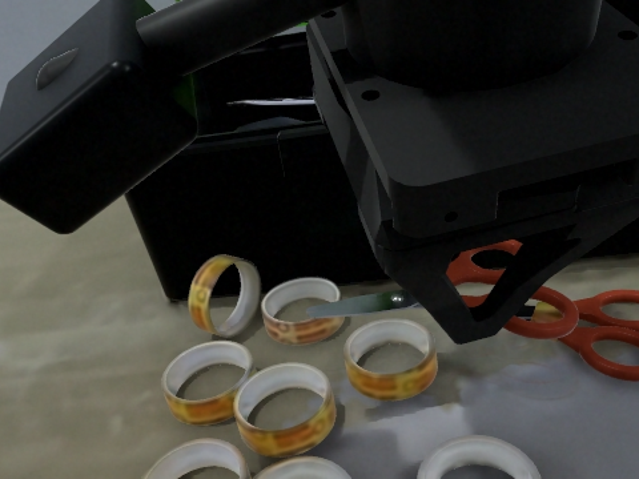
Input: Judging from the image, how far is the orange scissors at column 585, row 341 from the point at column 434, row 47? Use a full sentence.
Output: The Euclidean distance from the orange scissors at column 585, row 341 to the point at column 434, row 47 measures 158 millimetres.
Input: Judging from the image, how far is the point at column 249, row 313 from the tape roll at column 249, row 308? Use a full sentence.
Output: The Euclidean distance from the point at column 249, row 313 to the tape roll at column 249, row 308 measures 3 millimetres.
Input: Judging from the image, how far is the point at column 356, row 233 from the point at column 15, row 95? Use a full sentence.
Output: The Euclidean distance from the point at column 356, row 233 to the point at column 15, row 95 measures 169 millimetres.
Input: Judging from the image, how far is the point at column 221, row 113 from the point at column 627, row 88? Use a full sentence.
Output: The Euclidean distance from the point at column 221, row 113 to the point at column 627, row 88 measures 358 millimetres.
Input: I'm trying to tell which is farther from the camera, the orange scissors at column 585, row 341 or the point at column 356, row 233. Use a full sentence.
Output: Of the orange scissors at column 585, row 341 and the point at column 356, row 233, the more distant from the viewpoint is the point at column 356, row 233.
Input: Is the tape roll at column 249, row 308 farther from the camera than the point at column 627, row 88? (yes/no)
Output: yes
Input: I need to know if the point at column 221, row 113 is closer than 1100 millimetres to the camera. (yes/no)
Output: yes
